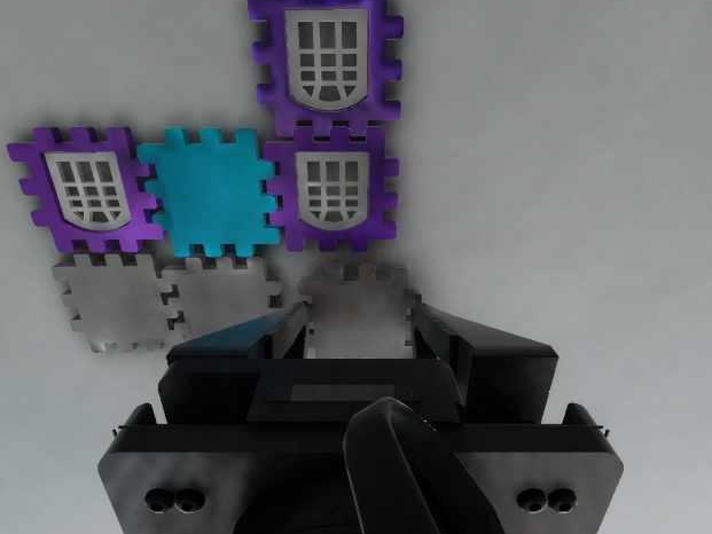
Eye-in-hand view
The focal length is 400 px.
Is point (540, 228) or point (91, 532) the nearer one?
Point (540, 228) is closest.
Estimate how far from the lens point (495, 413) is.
Maybe 106 mm.
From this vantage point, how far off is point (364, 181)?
Close to 163 mm.
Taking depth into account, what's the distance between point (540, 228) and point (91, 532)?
Roughly 331 mm in a straight line.
